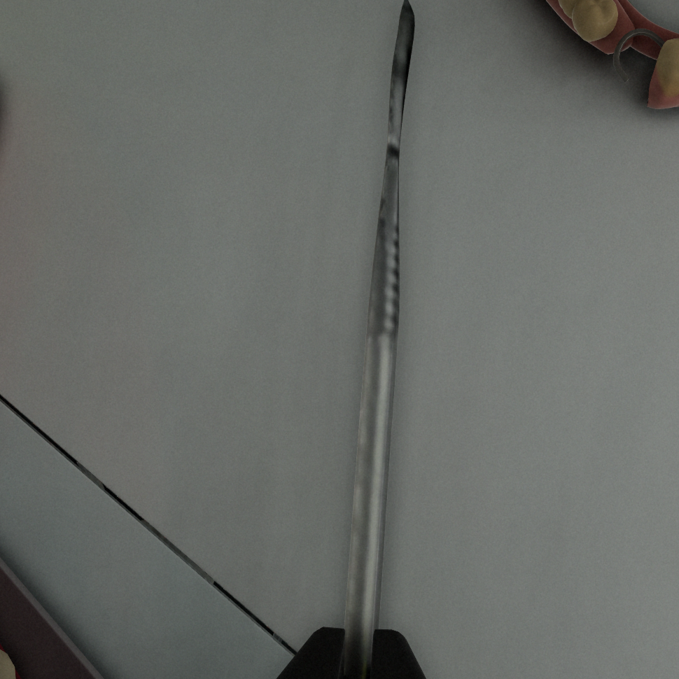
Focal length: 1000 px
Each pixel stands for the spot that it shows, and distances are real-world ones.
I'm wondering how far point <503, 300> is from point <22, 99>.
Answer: 8.9 centimetres
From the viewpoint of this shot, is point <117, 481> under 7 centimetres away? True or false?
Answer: false
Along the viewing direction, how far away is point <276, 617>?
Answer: 14.4 centimetres
